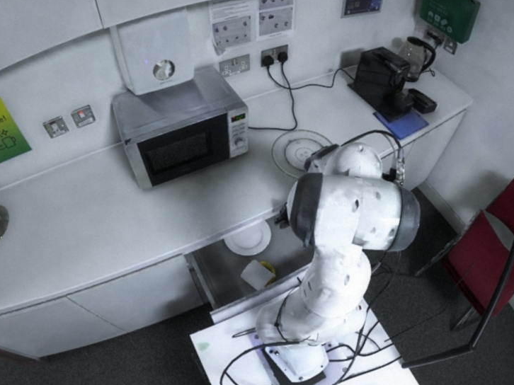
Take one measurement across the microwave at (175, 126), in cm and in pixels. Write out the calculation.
True size: about 43.3 cm
Edges: (123, 144), (245, 104)
Size in the image = sqrt((245 - 123)^2 + (144 - 104)^2) = 128 px
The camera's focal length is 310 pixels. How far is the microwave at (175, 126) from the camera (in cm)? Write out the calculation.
Depth = focal length * true size / size in the image = 310 * 43.3 / 128 = 104.9 cm
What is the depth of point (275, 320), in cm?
56.5
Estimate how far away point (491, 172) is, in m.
1.402
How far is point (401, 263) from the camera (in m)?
1.696
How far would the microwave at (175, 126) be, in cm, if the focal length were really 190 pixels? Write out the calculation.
Depth = focal length * true size / size in the image = 190 * 43.3 / 128 = 64.3 cm
